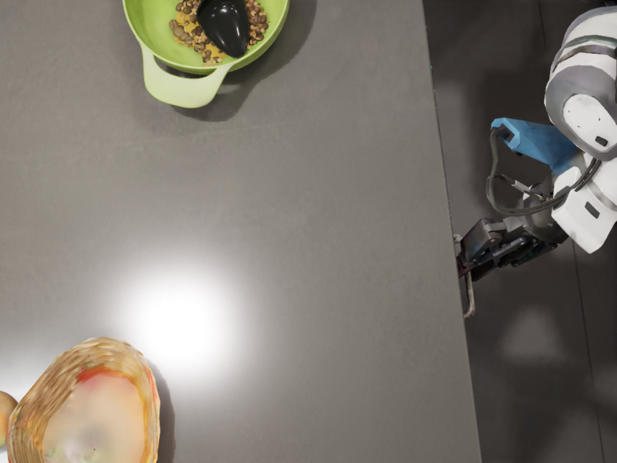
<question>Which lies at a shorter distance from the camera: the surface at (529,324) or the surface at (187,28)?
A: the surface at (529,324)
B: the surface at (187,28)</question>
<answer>B: the surface at (187,28)</answer>
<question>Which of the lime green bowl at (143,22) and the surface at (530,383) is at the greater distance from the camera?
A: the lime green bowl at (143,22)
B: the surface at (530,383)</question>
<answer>B: the surface at (530,383)</answer>
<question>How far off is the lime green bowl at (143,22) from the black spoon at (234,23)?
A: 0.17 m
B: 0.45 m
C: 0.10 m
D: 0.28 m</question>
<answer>C: 0.10 m</answer>
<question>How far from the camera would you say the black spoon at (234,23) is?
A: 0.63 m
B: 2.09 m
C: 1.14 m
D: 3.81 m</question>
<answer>B: 2.09 m</answer>
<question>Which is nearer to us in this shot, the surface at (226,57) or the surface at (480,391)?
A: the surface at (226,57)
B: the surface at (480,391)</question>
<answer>A: the surface at (226,57)</answer>
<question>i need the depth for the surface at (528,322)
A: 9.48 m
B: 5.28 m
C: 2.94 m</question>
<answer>C: 2.94 m</answer>
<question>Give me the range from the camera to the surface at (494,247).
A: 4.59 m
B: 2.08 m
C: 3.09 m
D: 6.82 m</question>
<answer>B: 2.08 m</answer>
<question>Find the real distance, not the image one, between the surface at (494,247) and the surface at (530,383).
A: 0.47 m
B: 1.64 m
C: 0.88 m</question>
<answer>C: 0.88 m</answer>
